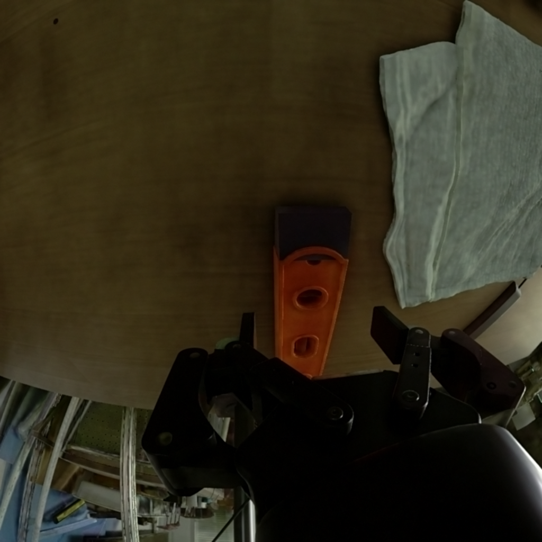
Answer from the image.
Along the camera's viewing axis, the point at <415, 24> is 8 centimeters out.
From the camera's viewpoint, the farther of the orange spirit level at <297, 275> and the long thin dark bar at <477, 327> is the long thin dark bar.
The segment joining the long thin dark bar at <477, 327> and the orange spirit level at <297, 275> has a length of 24 centimeters.
The picture puts the point at <21, 174> at a depth of 12 centimeters.
Between the point at <79, 453> and the point at <111, 147>, the nearer to the camera turns out to be the point at <111, 147>.
